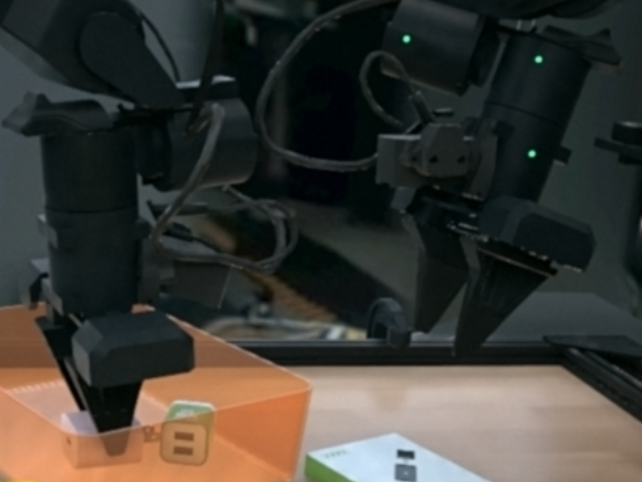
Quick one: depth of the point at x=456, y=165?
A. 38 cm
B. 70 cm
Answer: B
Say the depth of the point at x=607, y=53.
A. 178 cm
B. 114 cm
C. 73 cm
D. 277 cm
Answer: C
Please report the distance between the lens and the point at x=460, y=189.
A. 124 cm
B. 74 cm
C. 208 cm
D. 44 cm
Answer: B
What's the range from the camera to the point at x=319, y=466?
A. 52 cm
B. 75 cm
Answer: B
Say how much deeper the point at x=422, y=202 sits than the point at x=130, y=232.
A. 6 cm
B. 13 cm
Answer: B
